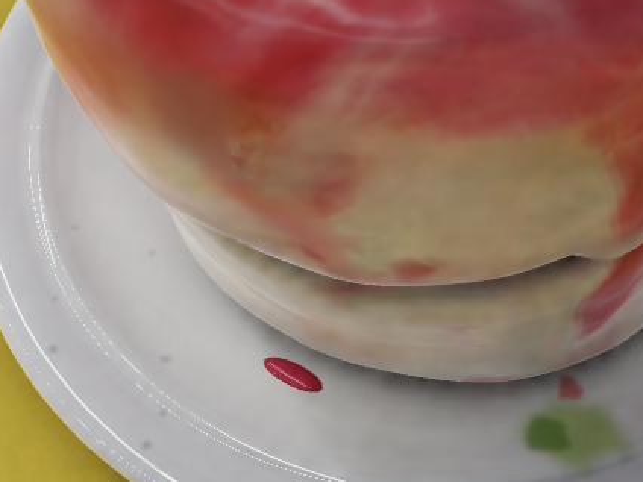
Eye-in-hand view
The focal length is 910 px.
Which is the more faraway one, the spot at [297, 182] or the spot at [108, 314]?
Answer: The spot at [108, 314] is farther.
Which is the more faraway one, the spot at [569, 241] or the spot at [21, 143]?
Answer: The spot at [21, 143] is farther.
Which is the more faraway one, the spot at [216, 349] or the spot at [539, 85]?
Answer: The spot at [216, 349] is farther.
Could you work out the distance between the spot at [21, 143] and the spot at [216, 349]?
Answer: About 40 mm apart.
the depth at the spot at [58, 150]?
Answer: 124 mm, roughly.
Determine the distance from the spot at [108, 314] to the spot at [539, 85].
Answer: ~68 mm
How far do you reckon the spot at [569, 241] is from the spot at [297, 182]?
Answer: Looks like 23 mm.
